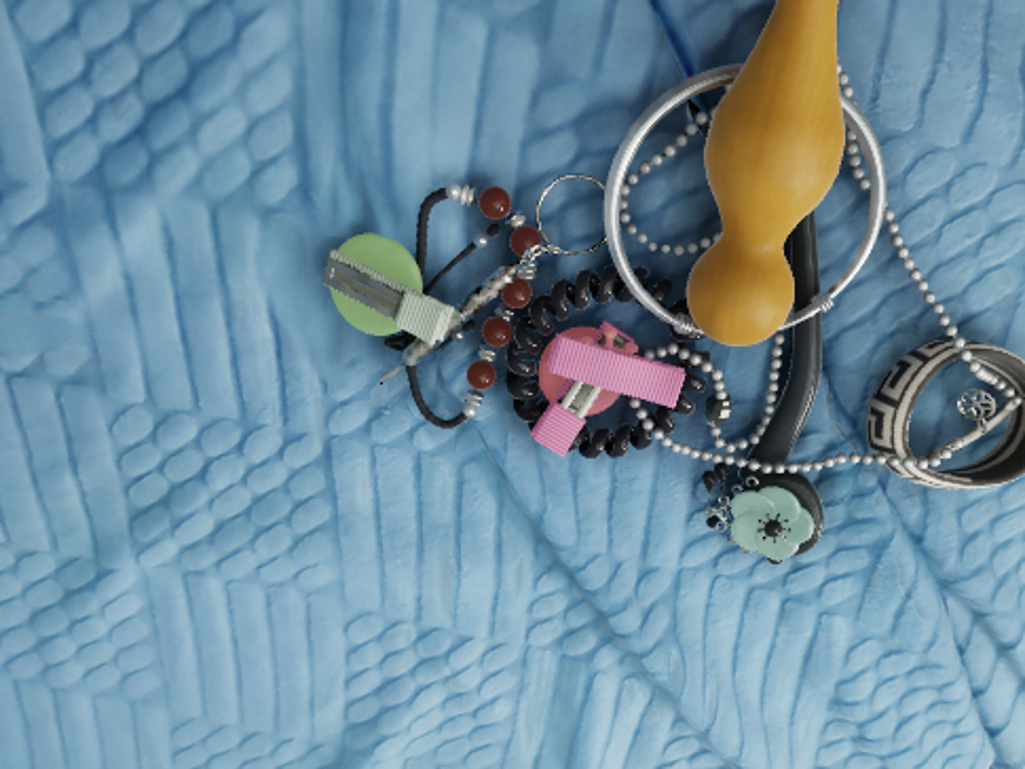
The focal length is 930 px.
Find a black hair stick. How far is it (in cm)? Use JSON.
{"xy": [783, 531], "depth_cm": 26.6}
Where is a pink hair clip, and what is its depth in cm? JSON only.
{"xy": [620, 362], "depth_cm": 23.9}
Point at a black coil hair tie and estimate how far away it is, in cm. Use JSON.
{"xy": [582, 284], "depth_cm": 23.4}
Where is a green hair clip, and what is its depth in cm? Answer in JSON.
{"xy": [375, 305], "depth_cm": 23.3}
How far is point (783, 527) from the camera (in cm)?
26.6
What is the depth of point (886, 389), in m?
0.25
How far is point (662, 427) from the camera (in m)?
0.25
